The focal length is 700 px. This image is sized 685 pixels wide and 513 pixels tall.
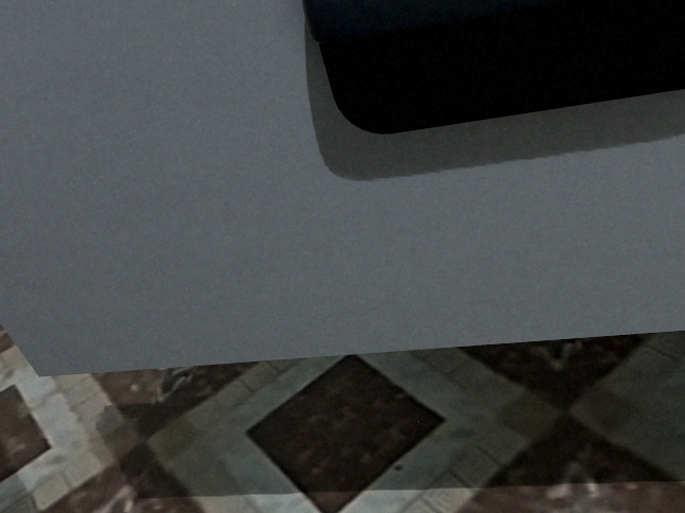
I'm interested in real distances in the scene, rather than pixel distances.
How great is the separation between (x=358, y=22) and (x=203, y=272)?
0.347ft

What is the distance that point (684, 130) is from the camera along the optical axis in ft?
0.574

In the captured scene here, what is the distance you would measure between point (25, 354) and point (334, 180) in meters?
0.145

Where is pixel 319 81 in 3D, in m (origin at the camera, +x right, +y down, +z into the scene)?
(-0.006, -0.045, 0.179)

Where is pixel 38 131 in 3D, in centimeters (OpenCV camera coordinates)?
(-8.6, -3.5, 20.0)

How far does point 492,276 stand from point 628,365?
0.262 metres

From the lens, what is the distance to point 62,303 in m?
0.244

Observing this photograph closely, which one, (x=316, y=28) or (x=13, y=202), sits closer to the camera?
(x=316, y=28)

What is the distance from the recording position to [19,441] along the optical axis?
1.664 feet

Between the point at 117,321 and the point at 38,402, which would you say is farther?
the point at 38,402

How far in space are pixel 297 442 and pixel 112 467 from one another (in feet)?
0.413

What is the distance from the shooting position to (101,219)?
0.714ft

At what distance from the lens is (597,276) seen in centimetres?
20.8

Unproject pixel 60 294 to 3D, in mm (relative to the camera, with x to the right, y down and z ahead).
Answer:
(-96, 13, 241)

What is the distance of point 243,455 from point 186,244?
26.3 centimetres

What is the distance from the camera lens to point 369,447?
0.429 metres

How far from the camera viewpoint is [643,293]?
0.209m

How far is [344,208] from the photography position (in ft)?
0.668

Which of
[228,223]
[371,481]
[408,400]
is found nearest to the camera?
[228,223]

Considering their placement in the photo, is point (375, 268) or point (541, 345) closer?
point (375, 268)

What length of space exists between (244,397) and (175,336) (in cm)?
25.0

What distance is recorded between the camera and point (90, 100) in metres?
0.191

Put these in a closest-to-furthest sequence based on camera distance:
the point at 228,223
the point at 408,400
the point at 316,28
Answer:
the point at 316,28
the point at 228,223
the point at 408,400
